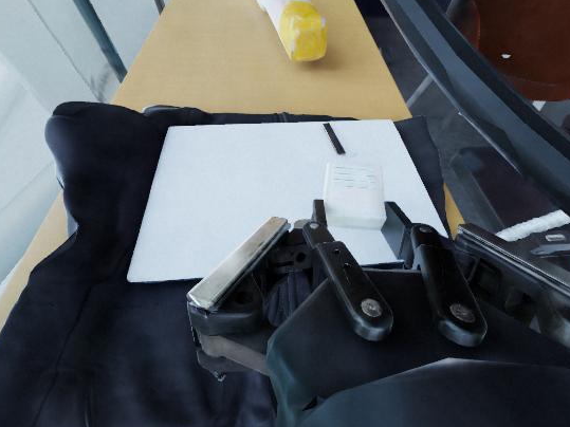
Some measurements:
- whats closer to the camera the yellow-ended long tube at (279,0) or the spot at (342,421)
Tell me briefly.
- The spot at (342,421), it seems.
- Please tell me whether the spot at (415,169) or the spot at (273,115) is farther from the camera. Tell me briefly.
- My answer is the spot at (273,115).
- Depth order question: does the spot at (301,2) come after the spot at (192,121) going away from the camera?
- Yes.
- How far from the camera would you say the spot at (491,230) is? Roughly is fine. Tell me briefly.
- It's 11 inches away.
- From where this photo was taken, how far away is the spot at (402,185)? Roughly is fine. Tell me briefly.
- It's about 11 inches away.
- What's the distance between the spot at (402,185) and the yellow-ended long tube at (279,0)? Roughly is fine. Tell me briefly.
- Around 15 inches, point to point.
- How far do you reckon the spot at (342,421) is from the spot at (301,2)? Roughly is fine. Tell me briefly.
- Just about 20 inches.
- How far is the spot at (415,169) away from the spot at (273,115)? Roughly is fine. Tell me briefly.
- About 8 inches, straight-line.
